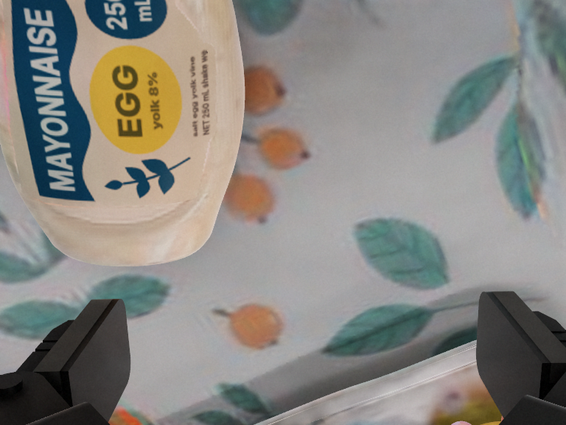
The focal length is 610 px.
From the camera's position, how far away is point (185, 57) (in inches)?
6.14

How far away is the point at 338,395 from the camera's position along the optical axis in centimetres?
25.4

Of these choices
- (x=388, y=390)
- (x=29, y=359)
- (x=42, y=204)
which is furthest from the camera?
(x=388, y=390)

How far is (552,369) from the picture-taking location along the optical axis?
0.357ft

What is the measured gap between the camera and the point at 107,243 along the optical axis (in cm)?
18.1

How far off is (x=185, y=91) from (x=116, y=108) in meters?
0.019

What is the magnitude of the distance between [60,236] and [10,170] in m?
0.024

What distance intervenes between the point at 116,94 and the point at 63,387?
7.8 cm

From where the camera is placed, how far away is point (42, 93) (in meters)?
0.157

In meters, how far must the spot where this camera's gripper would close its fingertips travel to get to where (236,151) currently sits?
0.058

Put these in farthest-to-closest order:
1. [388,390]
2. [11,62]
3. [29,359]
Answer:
[388,390] > [11,62] > [29,359]

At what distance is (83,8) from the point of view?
14.5 cm

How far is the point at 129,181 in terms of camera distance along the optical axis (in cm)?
17.0

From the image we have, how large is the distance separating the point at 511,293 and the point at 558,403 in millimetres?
48

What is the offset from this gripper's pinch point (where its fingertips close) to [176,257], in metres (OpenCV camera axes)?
(-0.038, -0.014, 0.036)

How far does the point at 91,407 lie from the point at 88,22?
0.318 ft

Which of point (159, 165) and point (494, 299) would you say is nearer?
point (494, 299)

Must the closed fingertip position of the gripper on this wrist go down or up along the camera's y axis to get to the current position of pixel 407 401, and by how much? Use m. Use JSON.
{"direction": "down", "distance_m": 0.060}

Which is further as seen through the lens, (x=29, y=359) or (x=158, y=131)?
(x=158, y=131)

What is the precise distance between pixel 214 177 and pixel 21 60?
6.0 cm

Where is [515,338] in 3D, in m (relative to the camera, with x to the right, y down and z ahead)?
(0.047, 0.025, 0.122)

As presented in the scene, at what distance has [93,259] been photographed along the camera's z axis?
187mm

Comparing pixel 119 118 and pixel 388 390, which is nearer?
pixel 119 118

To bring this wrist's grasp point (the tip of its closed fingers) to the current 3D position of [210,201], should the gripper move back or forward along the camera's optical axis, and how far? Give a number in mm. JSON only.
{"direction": "forward", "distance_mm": 29}

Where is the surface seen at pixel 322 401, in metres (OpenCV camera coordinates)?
(0.017, 0.080, 0.257)

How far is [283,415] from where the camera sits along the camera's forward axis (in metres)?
0.263

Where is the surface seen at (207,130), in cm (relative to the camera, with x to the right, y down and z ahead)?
(-2.1, -2.3, 16.9)
